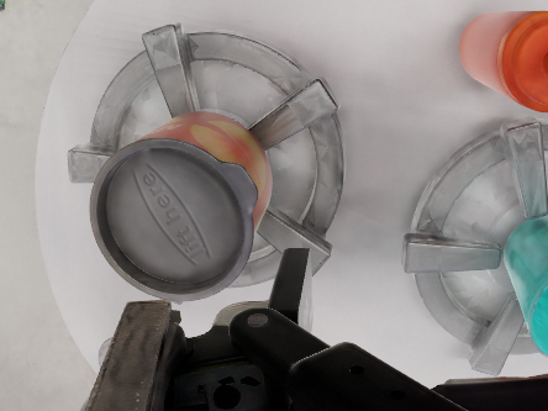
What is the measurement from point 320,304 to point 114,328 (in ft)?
0.415

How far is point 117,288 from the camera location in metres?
0.325

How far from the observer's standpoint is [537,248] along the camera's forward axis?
23.3 cm

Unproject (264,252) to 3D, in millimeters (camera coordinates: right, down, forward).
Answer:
(-5, 24, 297)

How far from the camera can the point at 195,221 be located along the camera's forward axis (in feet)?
0.724

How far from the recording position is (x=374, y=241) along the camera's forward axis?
293mm

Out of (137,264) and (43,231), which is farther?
(43,231)

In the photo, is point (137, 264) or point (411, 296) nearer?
point (137, 264)

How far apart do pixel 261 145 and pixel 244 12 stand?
6.5 cm

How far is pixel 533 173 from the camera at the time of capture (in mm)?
244

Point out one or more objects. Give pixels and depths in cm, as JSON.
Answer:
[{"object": "red ketchup bottle", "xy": [480, 45], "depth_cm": 20.5}]

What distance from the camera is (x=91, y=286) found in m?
0.328

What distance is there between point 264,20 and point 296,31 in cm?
1.6

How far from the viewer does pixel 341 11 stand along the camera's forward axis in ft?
0.842

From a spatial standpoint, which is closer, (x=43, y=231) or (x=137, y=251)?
(x=137, y=251)

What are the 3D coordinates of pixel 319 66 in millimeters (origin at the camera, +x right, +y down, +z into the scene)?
(21, -66, 267)

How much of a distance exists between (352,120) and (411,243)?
6.6cm

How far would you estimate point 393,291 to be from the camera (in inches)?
11.85
